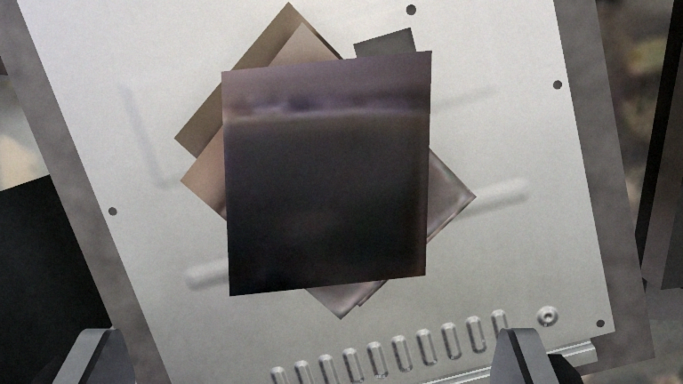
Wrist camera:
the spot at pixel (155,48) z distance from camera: 24.8 centimeters
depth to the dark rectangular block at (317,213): 18.6 centimeters
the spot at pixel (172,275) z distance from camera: 27.3 centimeters
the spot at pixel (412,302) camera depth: 27.6 centimeters
